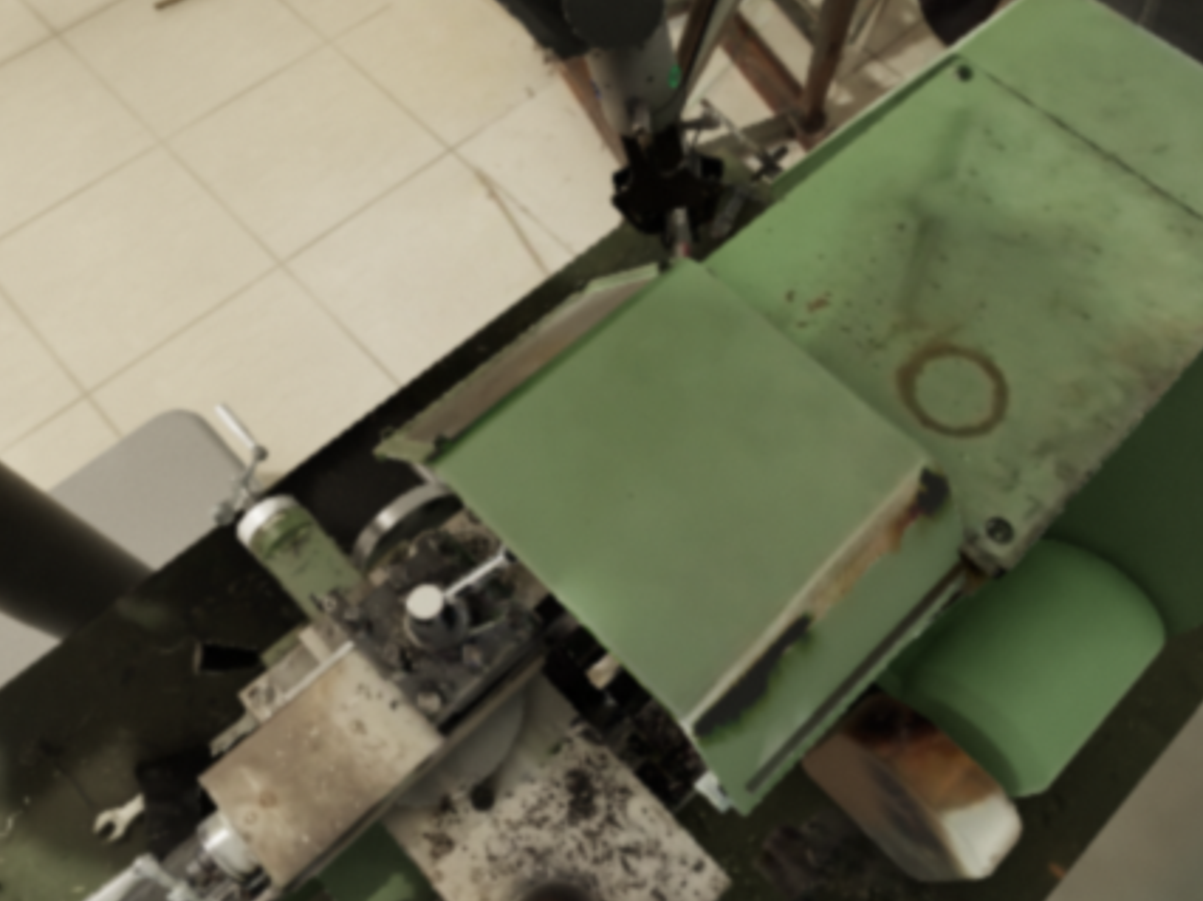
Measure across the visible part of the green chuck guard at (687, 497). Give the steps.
Physical size ≈ 12.8 cm
Opposite edges: (573, 614), (819, 364)
Size in the image = √((819 - 573)² + (614 - 364)²) = 351 px
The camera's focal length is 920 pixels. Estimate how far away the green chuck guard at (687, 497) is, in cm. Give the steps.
Distance = focal length · physical size / size in the image = 920 · 12.8 / 351 = 33.5 cm
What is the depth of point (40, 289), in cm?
180.0
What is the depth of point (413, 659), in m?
0.414
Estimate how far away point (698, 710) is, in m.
0.286
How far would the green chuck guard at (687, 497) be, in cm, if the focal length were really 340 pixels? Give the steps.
Distance = focal length · physical size / size in the image = 340 · 12.8 / 351 = 12.4 cm
